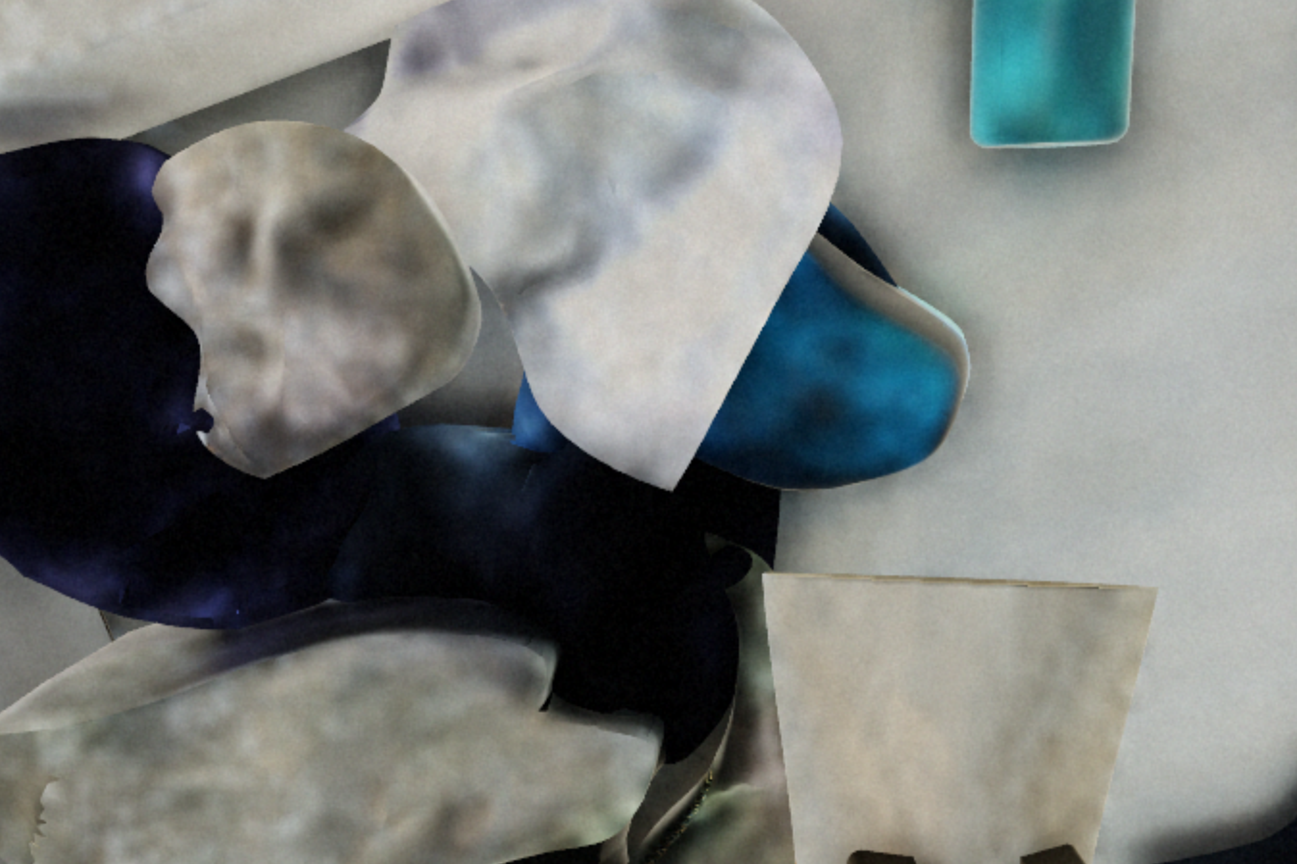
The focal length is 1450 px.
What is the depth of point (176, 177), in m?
0.238
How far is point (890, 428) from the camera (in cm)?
24.3
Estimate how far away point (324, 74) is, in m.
0.278
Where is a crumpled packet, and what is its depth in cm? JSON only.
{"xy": [106, 764], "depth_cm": 23.2}
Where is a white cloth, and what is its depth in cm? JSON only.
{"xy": [637, 172], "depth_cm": 22.6}
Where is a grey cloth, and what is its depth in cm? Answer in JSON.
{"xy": [353, 281], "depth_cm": 22.5}
